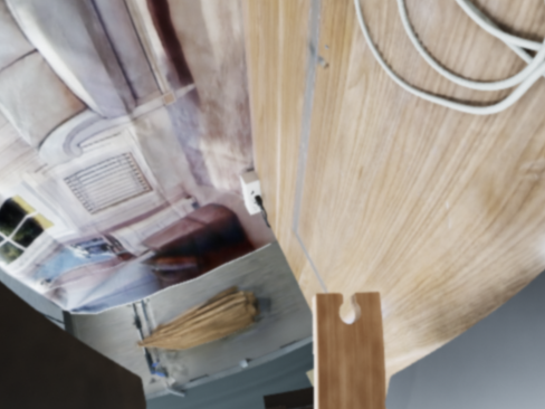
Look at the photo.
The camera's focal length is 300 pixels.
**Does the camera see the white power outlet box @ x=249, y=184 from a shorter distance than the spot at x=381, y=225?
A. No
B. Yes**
A

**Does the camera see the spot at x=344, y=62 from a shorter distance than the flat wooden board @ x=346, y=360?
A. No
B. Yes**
A

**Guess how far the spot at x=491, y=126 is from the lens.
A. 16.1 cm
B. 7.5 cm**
A

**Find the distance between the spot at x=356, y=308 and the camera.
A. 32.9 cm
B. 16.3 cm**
B

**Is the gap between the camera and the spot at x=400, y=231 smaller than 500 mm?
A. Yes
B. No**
A

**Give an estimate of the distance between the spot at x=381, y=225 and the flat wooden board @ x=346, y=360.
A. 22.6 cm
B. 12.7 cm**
A

